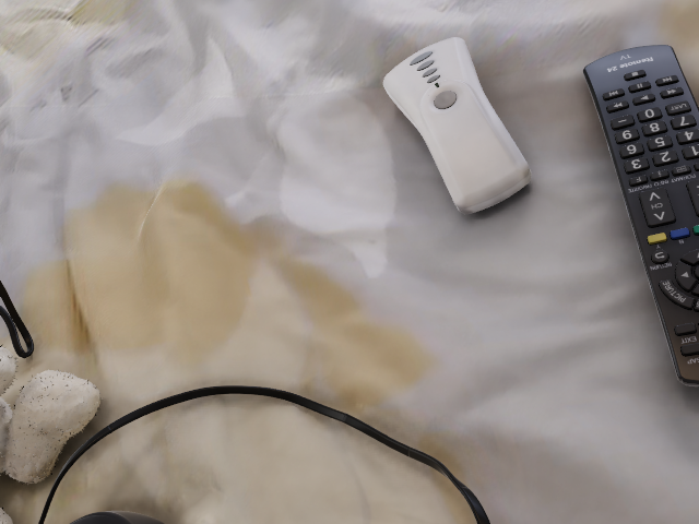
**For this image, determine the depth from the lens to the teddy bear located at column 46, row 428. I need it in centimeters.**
43.8

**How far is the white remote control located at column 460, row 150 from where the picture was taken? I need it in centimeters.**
44.3

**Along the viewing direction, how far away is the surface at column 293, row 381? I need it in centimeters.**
44.0

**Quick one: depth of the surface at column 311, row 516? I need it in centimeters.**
38.5

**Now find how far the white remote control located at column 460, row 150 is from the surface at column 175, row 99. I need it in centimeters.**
29.9

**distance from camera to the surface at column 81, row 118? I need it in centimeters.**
65.3

